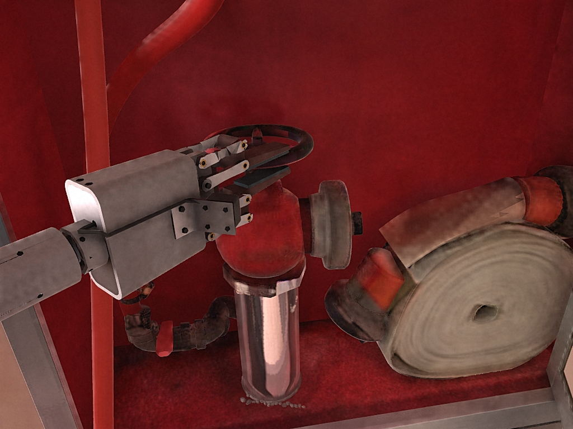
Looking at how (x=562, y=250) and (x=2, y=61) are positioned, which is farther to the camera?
(x=562, y=250)

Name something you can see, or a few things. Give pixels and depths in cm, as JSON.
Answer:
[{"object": "red hose", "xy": [101, 152], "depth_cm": 40.5}, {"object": "rolled fire hose", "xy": [450, 316], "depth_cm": 58.5}, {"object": "chrome hydrant riser pipe", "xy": [275, 357], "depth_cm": 57.5}, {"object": "dark pipe fitting", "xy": [205, 333], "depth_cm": 57.5}]

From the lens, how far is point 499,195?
565mm

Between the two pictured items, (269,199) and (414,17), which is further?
(414,17)

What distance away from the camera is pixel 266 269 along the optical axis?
1.633 ft

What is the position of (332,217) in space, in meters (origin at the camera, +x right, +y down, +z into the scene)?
(0.049, 0.003, 0.484)

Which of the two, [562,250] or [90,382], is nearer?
[562,250]

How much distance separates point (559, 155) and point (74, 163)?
0.649 meters

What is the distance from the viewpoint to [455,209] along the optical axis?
0.573m

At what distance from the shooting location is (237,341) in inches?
28.28

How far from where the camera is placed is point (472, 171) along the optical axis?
67.5cm

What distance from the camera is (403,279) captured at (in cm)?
56.7

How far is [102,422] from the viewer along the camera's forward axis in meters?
0.474

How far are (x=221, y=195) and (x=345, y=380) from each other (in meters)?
0.412

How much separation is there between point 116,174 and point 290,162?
0.186m

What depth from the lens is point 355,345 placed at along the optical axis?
2.304 feet

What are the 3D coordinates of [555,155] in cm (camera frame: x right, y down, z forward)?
(37.5, -8.2, 62.6)

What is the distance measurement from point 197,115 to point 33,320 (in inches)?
11.80
